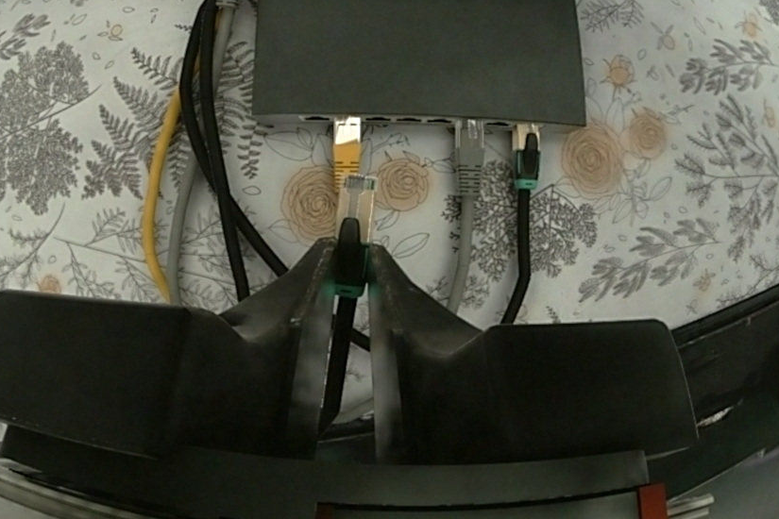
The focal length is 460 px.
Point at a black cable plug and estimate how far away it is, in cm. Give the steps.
Location: (352, 215)
Edges: (348, 297), (358, 174)
Apparent size = √((358 − 348)² + (297 − 174)²) = 123 px
Real size ≈ 3.9 cm
Distance = focal length × real size ÷ apparent size = 460 × 3.9 ÷ 123 = 14.6 cm
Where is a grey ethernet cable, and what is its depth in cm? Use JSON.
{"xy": [175, 286], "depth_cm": 22.1}
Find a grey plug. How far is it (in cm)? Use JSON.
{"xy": [465, 140], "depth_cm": 20.5}
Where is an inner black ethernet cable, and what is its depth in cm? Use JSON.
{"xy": [203, 56], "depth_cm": 19.6}
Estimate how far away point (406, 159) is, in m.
0.224
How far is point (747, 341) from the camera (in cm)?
21.6
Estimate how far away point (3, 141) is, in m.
0.239
